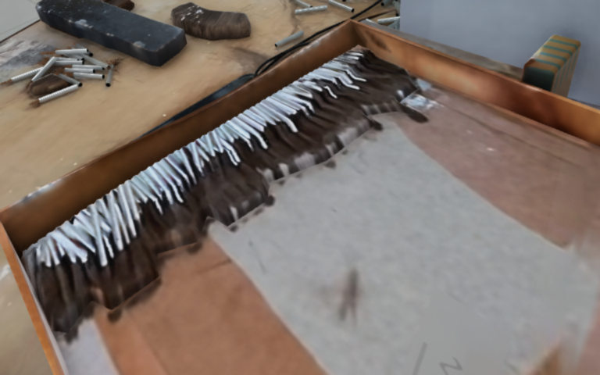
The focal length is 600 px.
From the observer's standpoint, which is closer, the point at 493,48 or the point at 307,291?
the point at 307,291

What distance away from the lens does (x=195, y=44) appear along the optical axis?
0.54m

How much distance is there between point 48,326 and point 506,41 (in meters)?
0.36

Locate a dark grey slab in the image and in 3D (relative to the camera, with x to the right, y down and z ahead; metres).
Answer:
(131, 30), at (-0.151, -0.141, 0.535)

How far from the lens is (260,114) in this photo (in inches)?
15.33

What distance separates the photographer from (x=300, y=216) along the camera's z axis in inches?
12.98

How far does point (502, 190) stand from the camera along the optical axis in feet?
1.09

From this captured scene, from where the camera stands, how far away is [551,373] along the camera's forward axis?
9.90 inches

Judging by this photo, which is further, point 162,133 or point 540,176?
point 162,133

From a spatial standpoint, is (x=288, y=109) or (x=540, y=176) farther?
(x=288, y=109)

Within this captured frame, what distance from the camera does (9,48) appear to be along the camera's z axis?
569 millimetres

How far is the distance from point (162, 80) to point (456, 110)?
251 millimetres

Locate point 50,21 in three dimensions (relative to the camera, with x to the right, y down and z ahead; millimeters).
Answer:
(-240, -160, 575)

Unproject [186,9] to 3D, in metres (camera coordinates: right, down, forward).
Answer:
(-0.108, -0.170, 0.570)

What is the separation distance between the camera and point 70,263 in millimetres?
308

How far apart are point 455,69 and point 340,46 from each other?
90 millimetres

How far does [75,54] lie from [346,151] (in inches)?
12.41

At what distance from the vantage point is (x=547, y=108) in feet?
1.19
